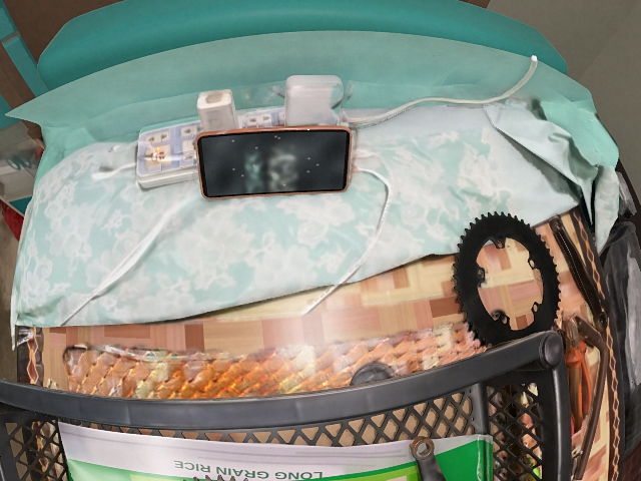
From the viewpoint of this photo, the black plastic crate at pixel x=532, y=357 is 181 millimetres away.
Looking through the camera, the small white charger at pixel x=210, y=117 is about 267 millimetres away.
The depth of the black chainring at pixel x=537, y=253 is 336 millimetres.
